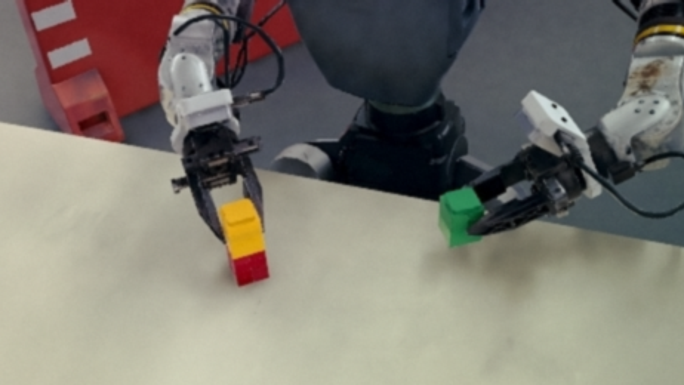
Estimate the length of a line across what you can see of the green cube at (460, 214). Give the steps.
Actual size ≈ 5.1 cm
Edges: (455, 191), (467, 243)
Size in the image = √((467 − 455)² + (243 − 191)²) = 53 px
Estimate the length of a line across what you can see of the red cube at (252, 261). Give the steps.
Actual size ≈ 3.6 cm
Edges: (229, 266), (266, 259)
Size in the image = √((266 − 229)² + (266 − 259)²) = 38 px
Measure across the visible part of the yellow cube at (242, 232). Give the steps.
Actual size ≈ 5.2 cm
Edges: (234, 201), (249, 254)
Size in the image = √((249 − 234)² + (254 − 201)²) = 55 px
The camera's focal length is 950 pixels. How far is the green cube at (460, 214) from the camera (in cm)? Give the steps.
Depth = focal length × actual size ÷ size in the image = 950 × 5.1 ÷ 53 = 91.4 cm
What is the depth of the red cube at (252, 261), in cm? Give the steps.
Depth = focal length × actual size ÷ size in the image = 950 × 3.6 ÷ 38 = 90.0 cm
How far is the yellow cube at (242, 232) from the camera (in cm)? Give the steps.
Depth = focal length × actual size ÷ size in the image = 950 × 5.2 ÷ 55 = 89.8 cm
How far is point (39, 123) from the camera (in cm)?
248.5
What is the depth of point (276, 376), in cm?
83.9
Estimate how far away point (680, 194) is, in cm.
200.4
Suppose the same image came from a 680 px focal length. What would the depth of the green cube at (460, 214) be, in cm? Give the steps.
Depth = focal length × actual size ÷ size in the image = 680 × 5.1 ÷ 53 = 65.4 cm
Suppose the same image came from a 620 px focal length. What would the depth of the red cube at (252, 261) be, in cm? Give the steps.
Depth = focal length × actual size ÷ size in the image = 620 × 3.6 ÷ 38 = 58.7 cm
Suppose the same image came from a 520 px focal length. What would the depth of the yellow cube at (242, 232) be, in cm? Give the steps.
Depth = focal length × actual size ÷ size in the image = 520 × 5.2 ÷ 55 = 49.2 cm
